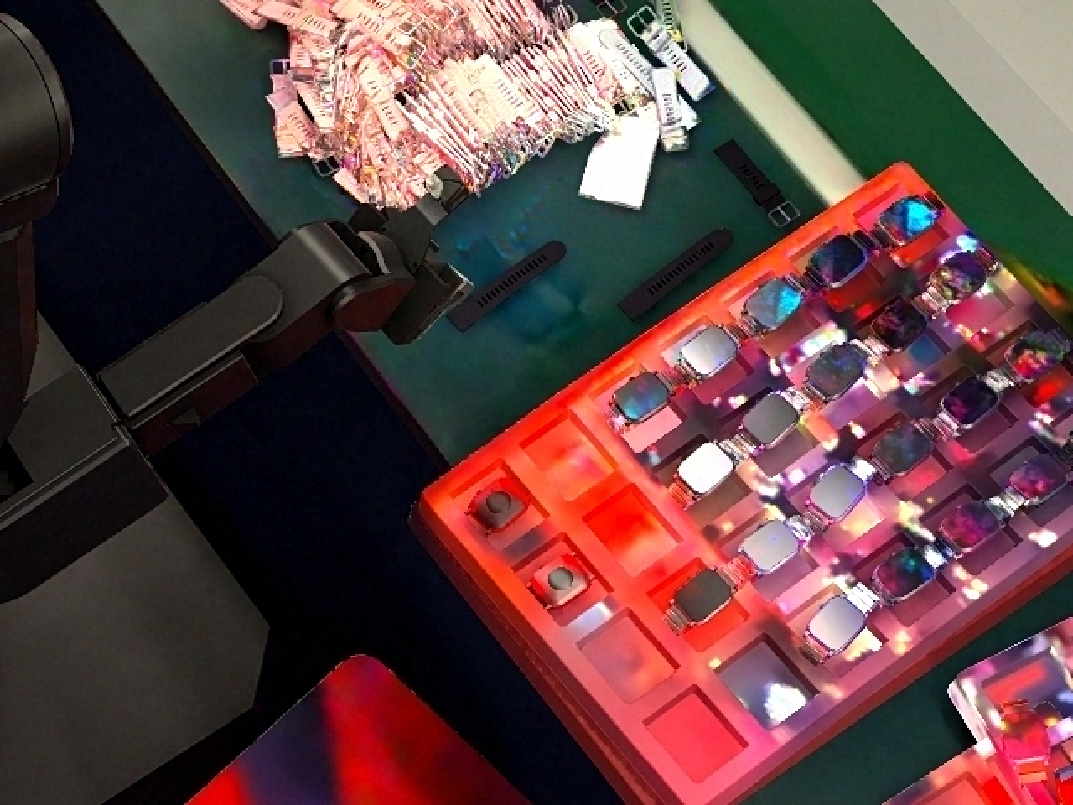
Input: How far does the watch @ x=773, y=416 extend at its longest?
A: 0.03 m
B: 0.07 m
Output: B: 0.07 m
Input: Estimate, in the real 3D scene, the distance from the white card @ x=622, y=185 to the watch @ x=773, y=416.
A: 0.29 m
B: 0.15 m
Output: A: 0.29 m
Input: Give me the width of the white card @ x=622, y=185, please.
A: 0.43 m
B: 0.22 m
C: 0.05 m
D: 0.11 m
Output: C: 0.05 m
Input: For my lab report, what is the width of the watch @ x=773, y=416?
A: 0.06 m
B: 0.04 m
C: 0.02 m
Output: B: 0.04 m
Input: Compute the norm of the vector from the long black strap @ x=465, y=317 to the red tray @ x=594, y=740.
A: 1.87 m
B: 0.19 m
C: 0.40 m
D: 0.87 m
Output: C: 0.40 m
